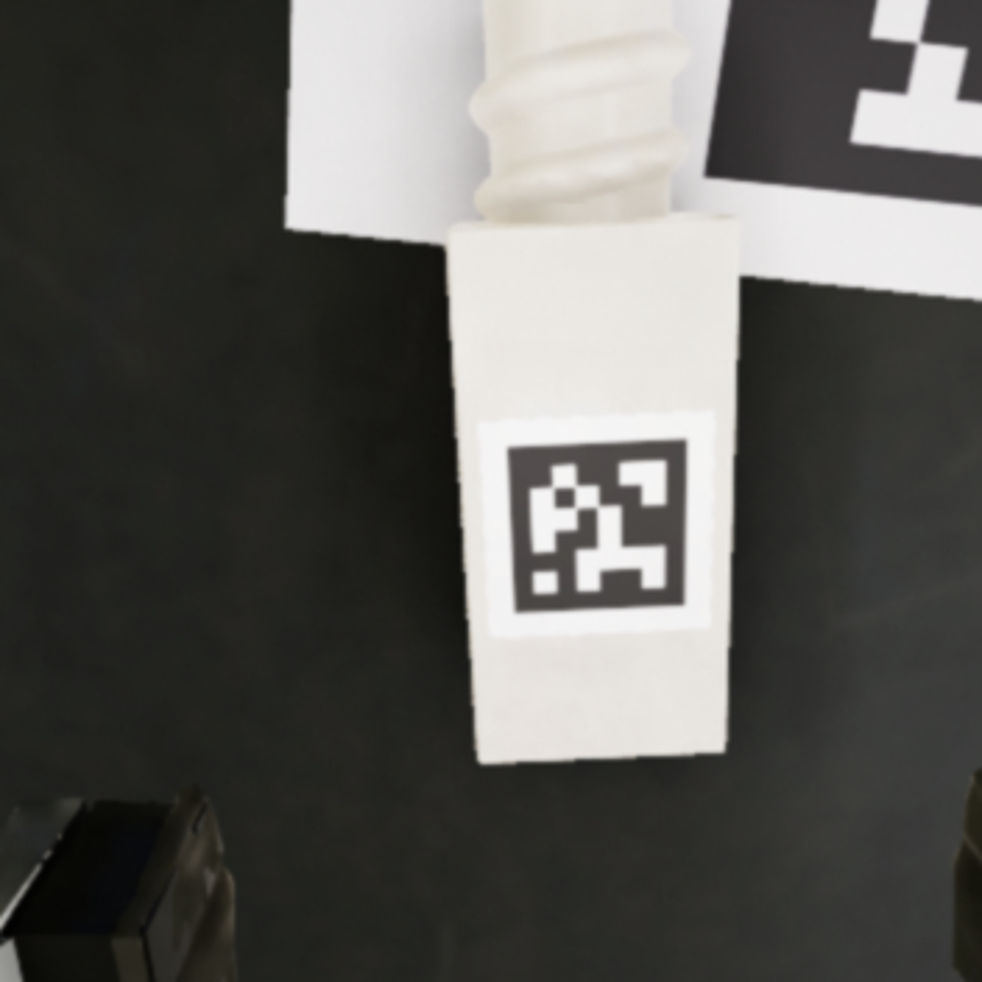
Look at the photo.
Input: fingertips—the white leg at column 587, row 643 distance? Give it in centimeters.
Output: 3.7
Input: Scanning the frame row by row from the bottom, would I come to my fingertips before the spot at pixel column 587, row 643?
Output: yes
